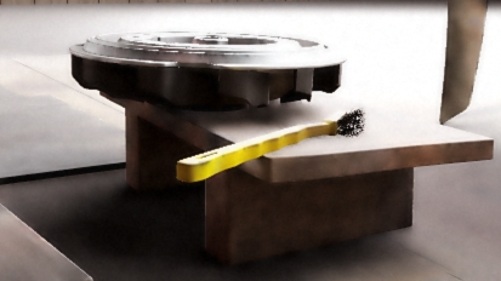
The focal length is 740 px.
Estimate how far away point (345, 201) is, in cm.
51.6
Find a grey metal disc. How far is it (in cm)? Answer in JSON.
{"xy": [175, 62], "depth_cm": 47.6}
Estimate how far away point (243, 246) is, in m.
0.48
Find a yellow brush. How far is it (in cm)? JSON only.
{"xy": [352, 125], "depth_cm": 47.4}
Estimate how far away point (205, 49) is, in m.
0.49
